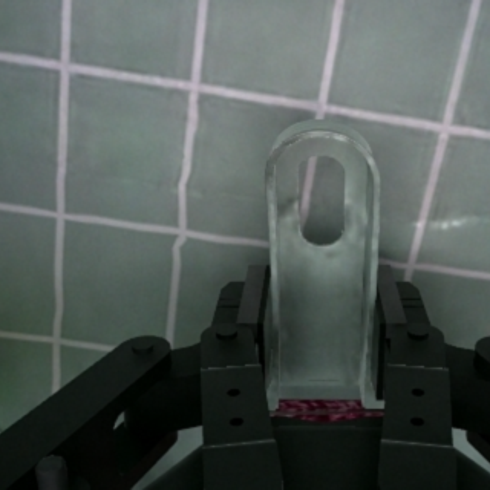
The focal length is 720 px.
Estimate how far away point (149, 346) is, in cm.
15.7
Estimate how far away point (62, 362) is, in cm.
25.4
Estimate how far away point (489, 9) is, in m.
0.21
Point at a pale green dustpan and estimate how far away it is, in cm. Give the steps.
Location: (340, 285)
Endpoints: (271, 265), (377, 263)
Span in pixels = sqrt((377 - 271)^2 + (265 - 263)^2) = 106 px
True span: about 2.6 cm
Depth = focal length * true span / span in pixels = 720 * 2.6 / 106 = 17.7 cm
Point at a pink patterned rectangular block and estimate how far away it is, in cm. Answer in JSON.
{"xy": [310, 401], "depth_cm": 23.4}
